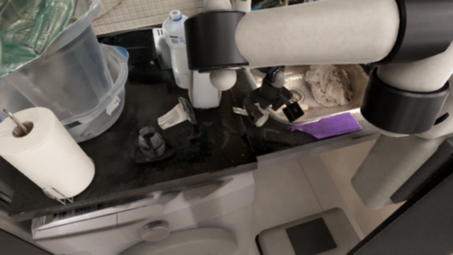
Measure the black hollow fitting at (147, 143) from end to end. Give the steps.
True size ≈ 8.8 cm
Opposite edges: (135, 144), (166, 143)
Size in pixels = √((166 − 135)² + (144 − 143)²) = 31 px
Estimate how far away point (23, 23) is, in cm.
53.2
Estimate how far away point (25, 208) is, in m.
0.694
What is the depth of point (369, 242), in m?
0.748
